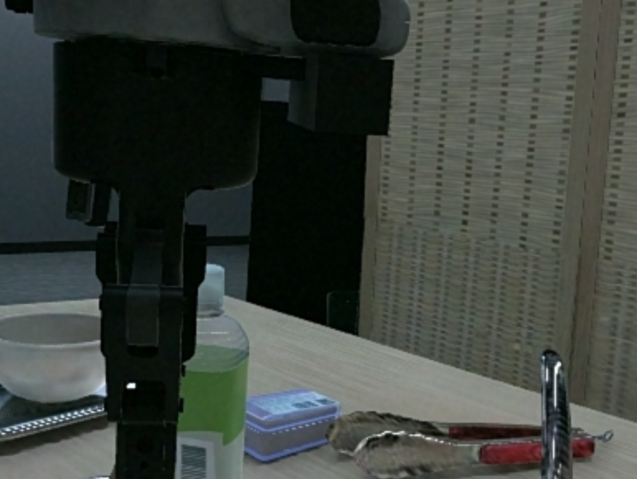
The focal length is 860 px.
Estimate the camera's range to the spot at 555,80. (in cm)
Approx. 141 cm
How far apart, point to point, are the spot at 591,86 and the spot at 555,80? (in cm)
Approx. 7 cm
Which is the more faraway one, the spot at 591,86 or the spot at 121,436?
The spot at 591,86
The spot at 378,251 is how far from the camera? (in cm)
Approx. 173 cm
Tell me how far into the scene the spot at 226,159 sits, measured from the camera. (in cm)
Approx. 30 cm
